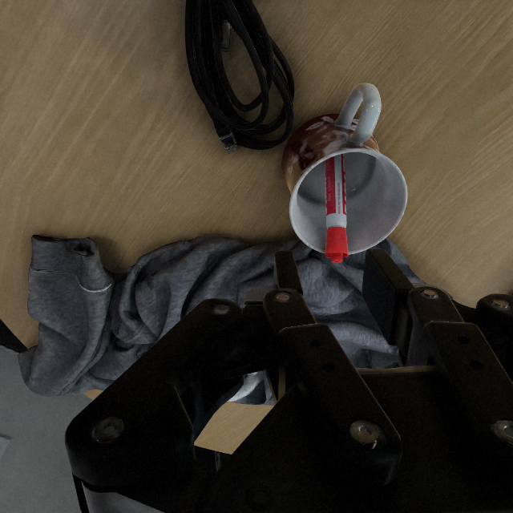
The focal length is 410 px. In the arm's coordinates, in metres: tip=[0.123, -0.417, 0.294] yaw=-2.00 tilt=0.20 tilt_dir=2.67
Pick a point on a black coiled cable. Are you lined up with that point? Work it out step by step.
Black coiled cable: pixel (203, 22)
Going straight down, the gripper lands at: (288, 121)
Gap right in the picture: about -0.067 m
Gap up in the picture: about 0.069 m
Picture right, in the arm's axes = (cos(yaw), sin(yaw)) = (cos(-2.00), sin(-2.00)) = (-0.416, -0.909)
Picture up, in the arm's axes = (-sin(yaw), cos(yaw)) = (0.909, -0.416)
Move = gap right * picture right + gap up * picture up = -0.067 * (-0.416, -0.909) + 0.069 * (0.909, -0.416) = (0.091, 0.032) m
Goal = tip + move = (0.123, -0.417) + (0.091, 0.032) = (0.214, -0.385) m
Length of the move = sqrt(0.091^2 + 0.032^2) = 0.096 m
Lined up (within 0.02 m)? 0.096 >= 0.02, so no
